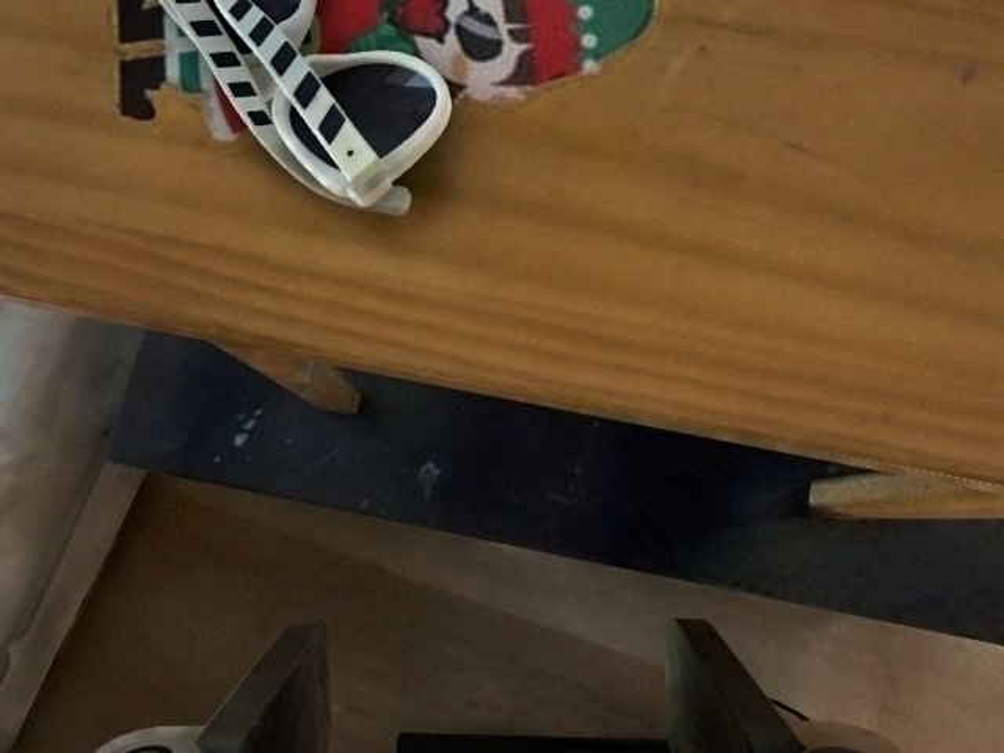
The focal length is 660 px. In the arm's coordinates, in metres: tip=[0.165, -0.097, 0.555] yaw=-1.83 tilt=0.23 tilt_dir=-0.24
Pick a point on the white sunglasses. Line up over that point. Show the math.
White sunglasses: pixel (320, 102)
Going straight down, the gripper lands at: (504, 535)
Error right in the picture ~ -0.045 m
Error up in the picture ~ 0.126 m
Picture right, in the arm's axes = (cos(yaw), sin(yaw)) = (cos(-1.83), sin(-1.83)) = (-0.256, -0.967)
Picture up, in the arm's axes = (-sin(yaw), cos(yaw)) = (0.967, -0.256)
Move = error right * picture right + error up * picture up = -0.045 * (-0.256, -0.967) + 0.126 * (0.967, -0.256) = (0.133, 0.011) m
New position = tip + move = (0.165, -0.097) + (0.133, 0.011) = (0.298, -0.086) m
Distance to move = sqrt(0.133**2 + 0.011**2) = 0.133 m
Lined up to begin with (within 0.02 m)? 0.133 >= 0.02, so no
